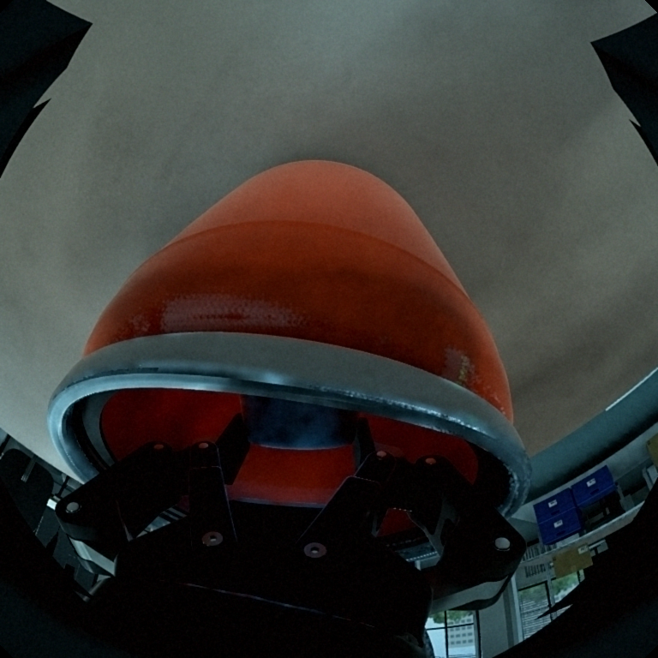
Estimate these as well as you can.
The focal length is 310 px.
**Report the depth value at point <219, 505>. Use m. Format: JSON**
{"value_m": 0.075}

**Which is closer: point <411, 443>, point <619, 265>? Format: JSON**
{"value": "point <411, 443>"}

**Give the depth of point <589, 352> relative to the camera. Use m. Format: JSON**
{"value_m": 0.308}

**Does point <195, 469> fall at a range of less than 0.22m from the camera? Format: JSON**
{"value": true}

